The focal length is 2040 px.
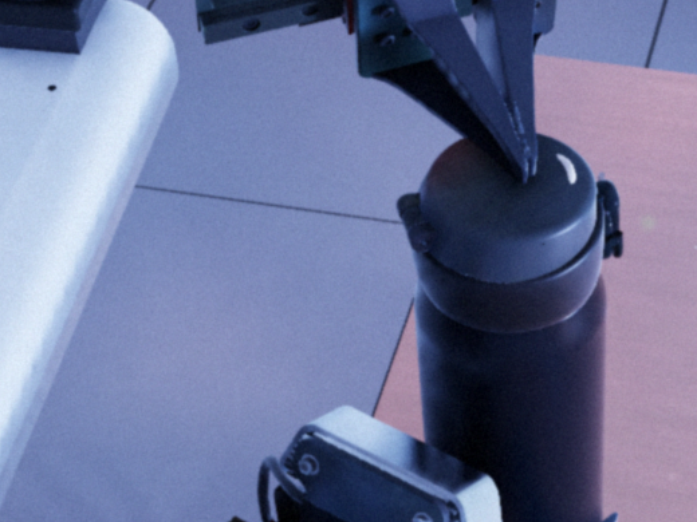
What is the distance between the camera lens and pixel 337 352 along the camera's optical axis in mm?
2044

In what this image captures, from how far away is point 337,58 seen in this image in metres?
2.376

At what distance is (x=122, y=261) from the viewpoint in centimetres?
216.4

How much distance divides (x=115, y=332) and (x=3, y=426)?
1065mm

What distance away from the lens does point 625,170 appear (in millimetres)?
1097

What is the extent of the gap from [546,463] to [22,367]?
1.362ft

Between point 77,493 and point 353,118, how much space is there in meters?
0.580

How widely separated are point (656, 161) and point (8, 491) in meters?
1.019

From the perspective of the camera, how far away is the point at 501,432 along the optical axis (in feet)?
2.282

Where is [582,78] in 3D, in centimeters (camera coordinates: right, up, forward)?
(13.2, 10.4, 115.5)

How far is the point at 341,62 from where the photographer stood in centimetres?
237.1

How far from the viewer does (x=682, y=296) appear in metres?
1.026

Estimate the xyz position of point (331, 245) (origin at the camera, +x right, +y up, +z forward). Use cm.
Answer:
(-1.7, 1.6, 215.5)

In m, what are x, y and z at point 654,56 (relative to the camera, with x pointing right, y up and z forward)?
(0.351, 0.235, 2.333)

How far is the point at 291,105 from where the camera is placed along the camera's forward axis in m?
2.323

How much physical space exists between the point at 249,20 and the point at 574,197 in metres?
0.124

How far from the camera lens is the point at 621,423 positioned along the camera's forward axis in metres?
0.970
